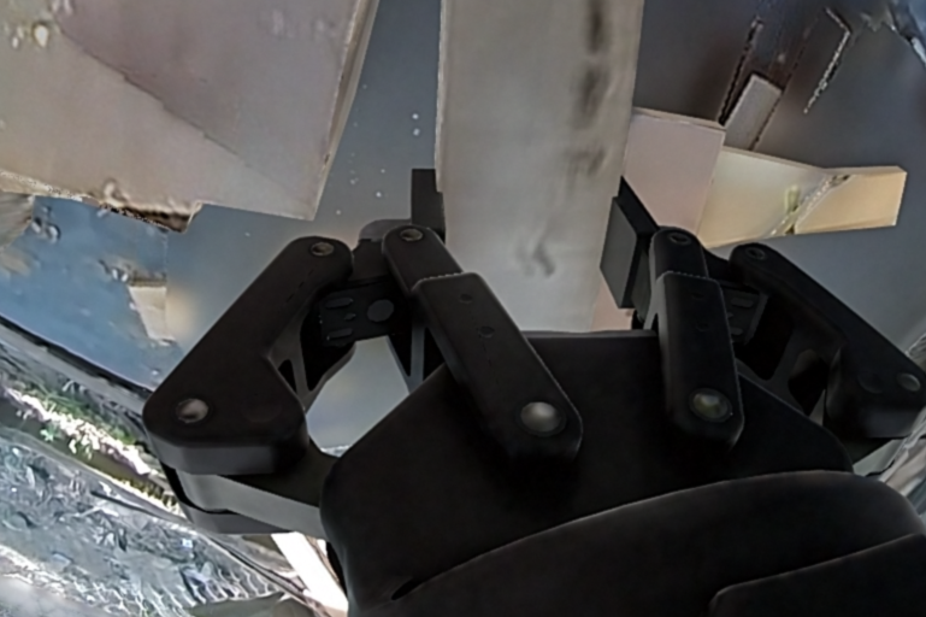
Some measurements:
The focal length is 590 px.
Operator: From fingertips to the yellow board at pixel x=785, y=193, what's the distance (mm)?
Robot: 304
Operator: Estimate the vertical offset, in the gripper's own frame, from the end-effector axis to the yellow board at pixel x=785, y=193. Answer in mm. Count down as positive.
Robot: 77
